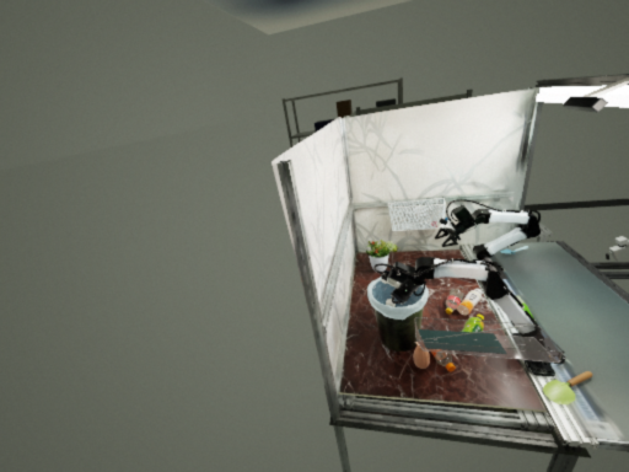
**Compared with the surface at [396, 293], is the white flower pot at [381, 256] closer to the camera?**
no

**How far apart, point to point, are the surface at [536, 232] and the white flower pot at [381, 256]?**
80 centimeters

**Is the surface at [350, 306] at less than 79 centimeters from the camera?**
no

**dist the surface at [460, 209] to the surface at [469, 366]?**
80 centimeters

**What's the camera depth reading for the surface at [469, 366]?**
112 centimeters

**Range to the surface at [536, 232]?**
143 centimeters

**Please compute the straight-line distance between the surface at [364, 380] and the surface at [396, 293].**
38 centimeters

